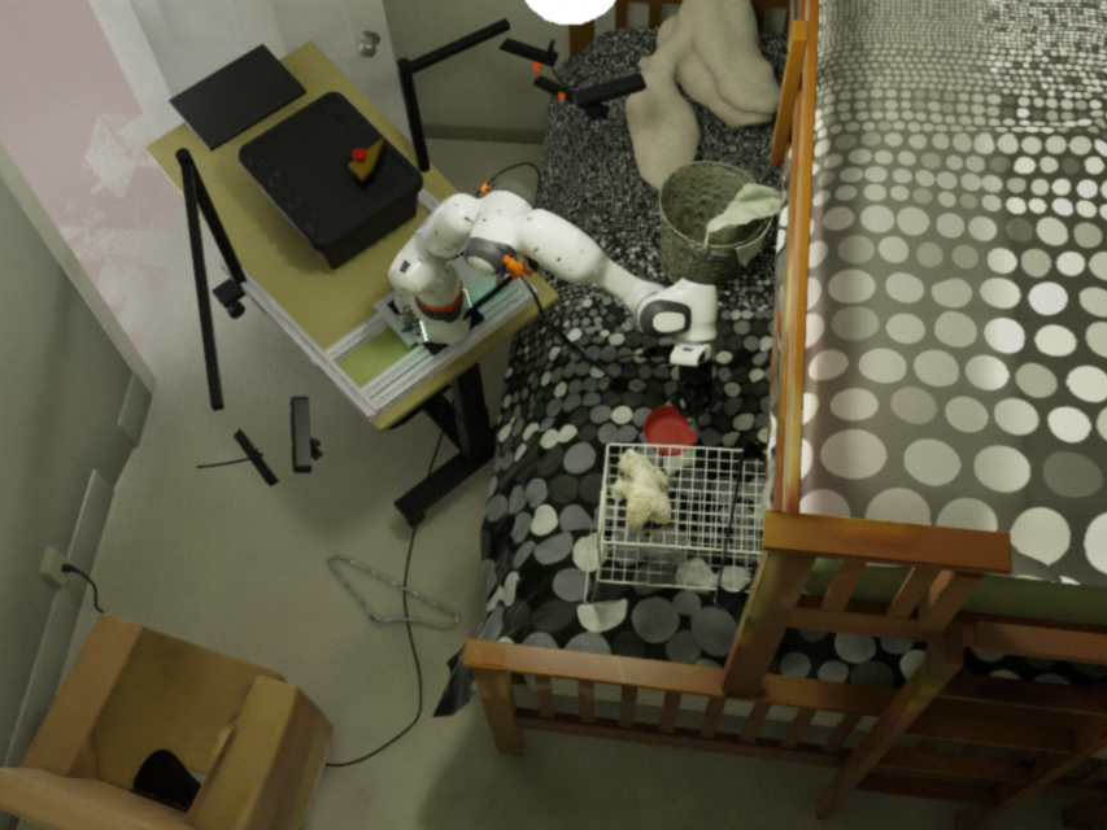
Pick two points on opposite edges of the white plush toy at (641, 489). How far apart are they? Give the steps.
Physical span ≈ 15.0 cm
Edge pixels: (632, 450), (649, 517)
Span in pixels = √((649 - 632)² + (517 - 450)²) = 69 px
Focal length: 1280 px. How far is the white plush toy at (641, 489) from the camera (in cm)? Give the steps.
Depth = focal length × physical span / span in pixels = 1280 × 15.0 / 69 = 278.3 cm
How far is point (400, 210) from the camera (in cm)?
341.9
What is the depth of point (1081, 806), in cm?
329.4
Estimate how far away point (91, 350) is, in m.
3.844
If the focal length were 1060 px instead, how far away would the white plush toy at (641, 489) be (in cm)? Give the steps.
Depth = focal length × physical span / span in pixels = 1060 × 15.0 / 69 = 230.4 cm
